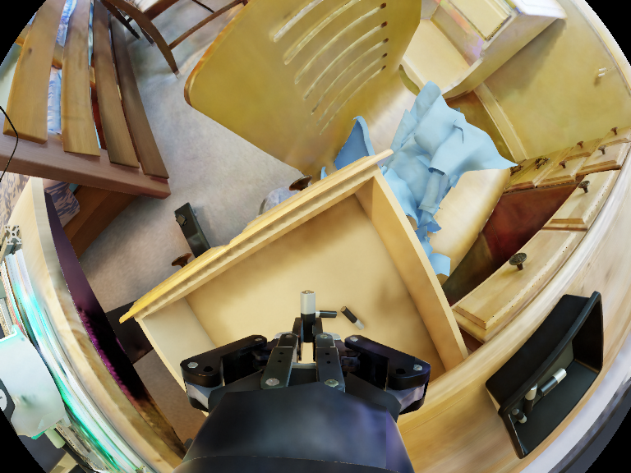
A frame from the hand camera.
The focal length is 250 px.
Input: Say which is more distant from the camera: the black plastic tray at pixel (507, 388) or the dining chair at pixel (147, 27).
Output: The dining chair
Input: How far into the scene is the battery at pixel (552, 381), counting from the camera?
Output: About 17.2 cm
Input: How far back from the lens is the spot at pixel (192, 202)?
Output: About 96.6 cm
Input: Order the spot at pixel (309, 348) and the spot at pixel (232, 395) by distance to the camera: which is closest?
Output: The spot at pixel (232, 395)
